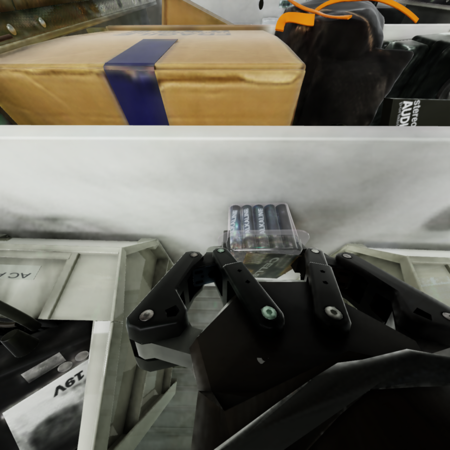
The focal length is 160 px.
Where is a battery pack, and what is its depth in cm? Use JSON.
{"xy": [270, 257], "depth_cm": 12.6}
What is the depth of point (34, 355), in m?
0.111
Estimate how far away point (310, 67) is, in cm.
28.1
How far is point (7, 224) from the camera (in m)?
0.179
